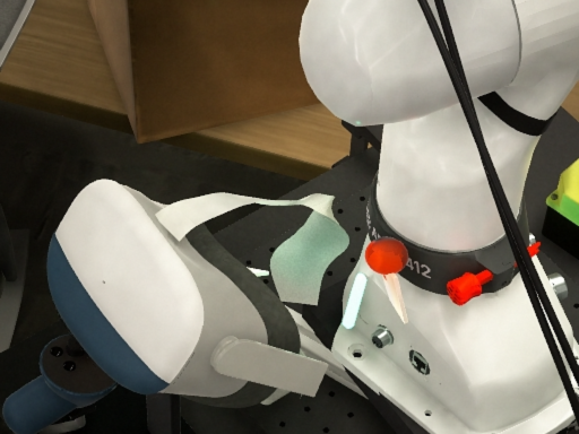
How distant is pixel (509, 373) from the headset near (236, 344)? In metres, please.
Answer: 0.23 metres
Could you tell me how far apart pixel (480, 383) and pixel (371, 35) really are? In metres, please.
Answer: 0.34 metres
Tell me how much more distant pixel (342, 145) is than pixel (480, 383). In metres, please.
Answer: 0.59 metres
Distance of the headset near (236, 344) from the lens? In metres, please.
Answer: 1.30 metres
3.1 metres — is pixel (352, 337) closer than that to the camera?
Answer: Yes
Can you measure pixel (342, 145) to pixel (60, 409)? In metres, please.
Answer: 0.64 metres
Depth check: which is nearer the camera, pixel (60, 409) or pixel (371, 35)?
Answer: Pixel (371, 35)
